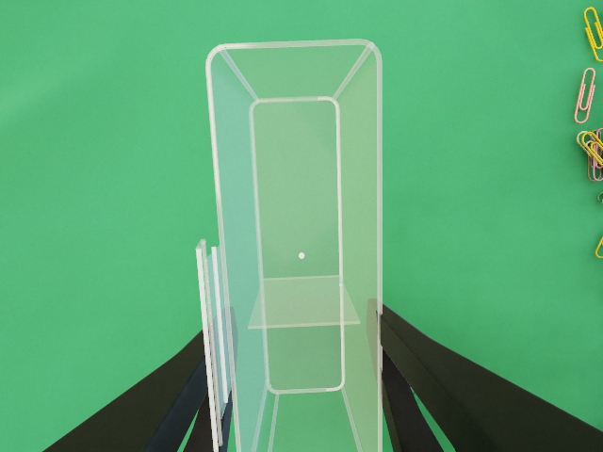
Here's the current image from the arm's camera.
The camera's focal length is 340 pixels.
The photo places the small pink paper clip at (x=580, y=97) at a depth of 0.18 m.
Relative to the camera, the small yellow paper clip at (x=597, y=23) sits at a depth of 0.17 m.
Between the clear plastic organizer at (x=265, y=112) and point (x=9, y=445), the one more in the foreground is the clear plastic organizer at (x=265, y=112).
